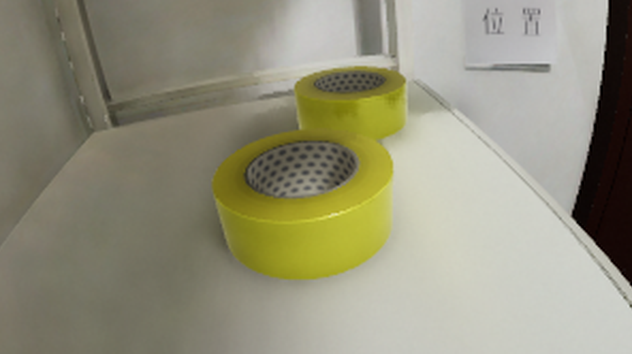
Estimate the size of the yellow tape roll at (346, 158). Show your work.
Actual size ≈ 11.3 cm
Opposite edges: (215, 203), (392, 203)
Size in the image = 392 - 215 = 177 px
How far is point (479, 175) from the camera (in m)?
0.31
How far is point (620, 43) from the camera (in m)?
0.59
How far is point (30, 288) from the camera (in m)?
0.27
